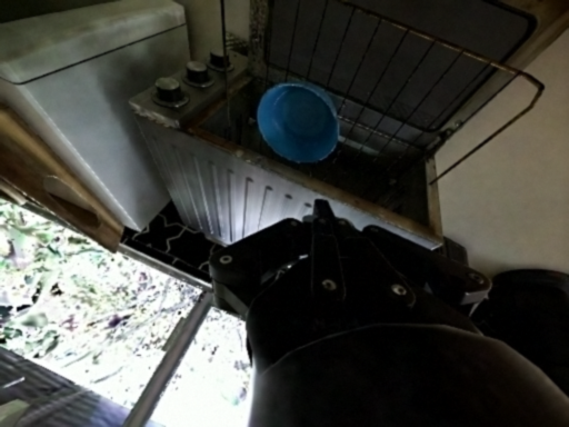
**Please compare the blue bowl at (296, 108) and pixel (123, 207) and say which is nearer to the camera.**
The blue bowl at (296, 108), it seems.

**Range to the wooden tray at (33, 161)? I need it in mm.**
It's about 277 mm away.

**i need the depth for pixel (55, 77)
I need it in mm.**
I'd estimate 233 mm.

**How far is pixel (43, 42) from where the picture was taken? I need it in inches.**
It's about 8.4 in away.

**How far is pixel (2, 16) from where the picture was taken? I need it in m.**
Around 0.213 m.

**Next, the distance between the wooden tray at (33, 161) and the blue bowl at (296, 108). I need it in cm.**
Somewhere around 37.2 cm.

